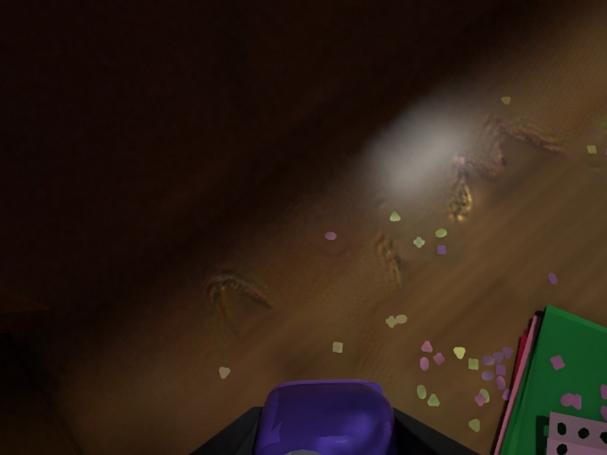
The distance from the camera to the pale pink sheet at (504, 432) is 0.140 m.
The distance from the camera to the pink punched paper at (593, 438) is 0.132 m.
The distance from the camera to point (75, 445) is 0.136 m.
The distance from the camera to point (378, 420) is 0.060 m.
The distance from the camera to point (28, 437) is 0.122 m.
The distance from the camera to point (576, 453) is 0.131 m.
